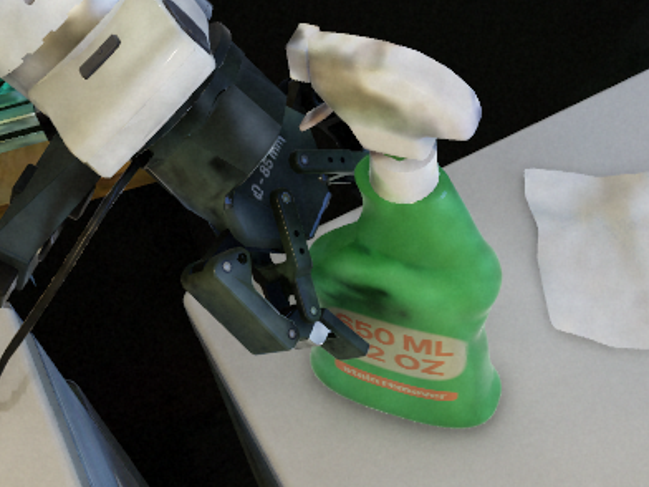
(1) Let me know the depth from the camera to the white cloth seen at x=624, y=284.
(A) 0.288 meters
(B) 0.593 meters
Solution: (B) 0.593 meters
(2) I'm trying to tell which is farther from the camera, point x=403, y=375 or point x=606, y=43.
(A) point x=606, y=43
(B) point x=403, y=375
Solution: (A) point x=606, y=43
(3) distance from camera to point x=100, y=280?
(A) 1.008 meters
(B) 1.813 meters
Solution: (B) 1.813 meters
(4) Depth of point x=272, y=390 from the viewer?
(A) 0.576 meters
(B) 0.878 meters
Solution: (A) 0.576 meters
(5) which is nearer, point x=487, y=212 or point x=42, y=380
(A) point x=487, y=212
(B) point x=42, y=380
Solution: (B) point x=42, y=380
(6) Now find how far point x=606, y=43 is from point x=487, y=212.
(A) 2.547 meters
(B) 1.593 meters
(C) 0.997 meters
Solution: (B) 1.593 meters
